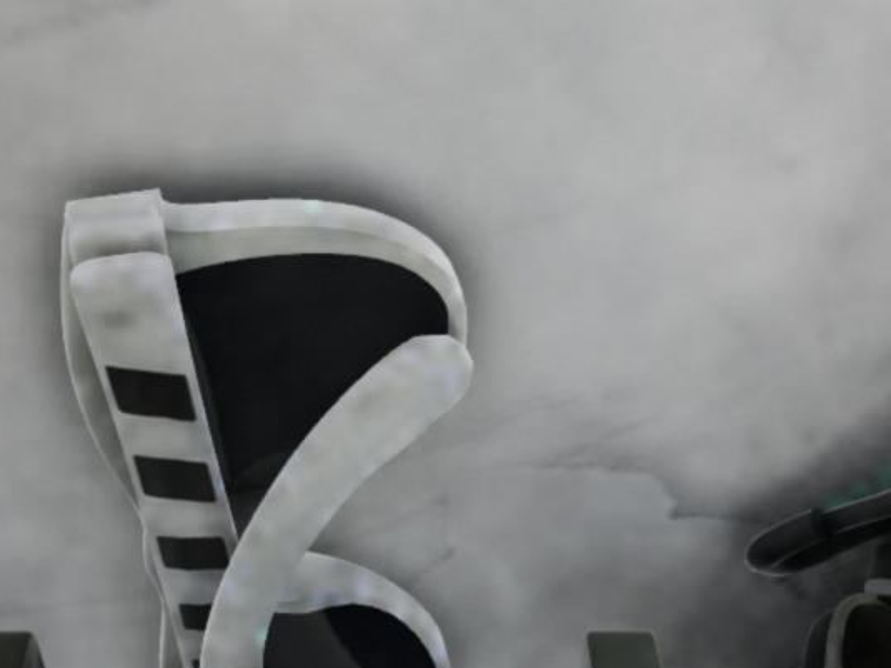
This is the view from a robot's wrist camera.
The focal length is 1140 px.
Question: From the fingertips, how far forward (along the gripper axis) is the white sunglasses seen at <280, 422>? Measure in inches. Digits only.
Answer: 0.9

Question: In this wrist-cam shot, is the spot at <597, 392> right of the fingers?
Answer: yes

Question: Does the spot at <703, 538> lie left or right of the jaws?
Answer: right

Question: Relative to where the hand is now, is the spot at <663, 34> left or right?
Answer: right

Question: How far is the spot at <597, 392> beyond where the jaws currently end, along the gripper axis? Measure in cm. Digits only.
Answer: 2.9

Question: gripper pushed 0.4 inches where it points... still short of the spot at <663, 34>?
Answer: yes

